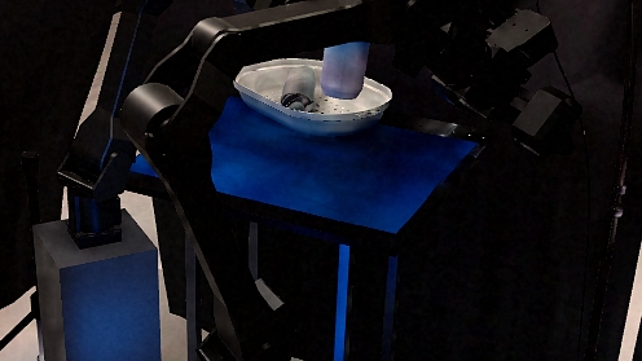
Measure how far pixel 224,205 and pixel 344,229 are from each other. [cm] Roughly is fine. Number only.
19
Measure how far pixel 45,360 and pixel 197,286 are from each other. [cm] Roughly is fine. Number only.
31
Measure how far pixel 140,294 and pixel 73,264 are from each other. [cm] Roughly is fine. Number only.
11
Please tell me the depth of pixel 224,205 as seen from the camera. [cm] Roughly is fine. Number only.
163
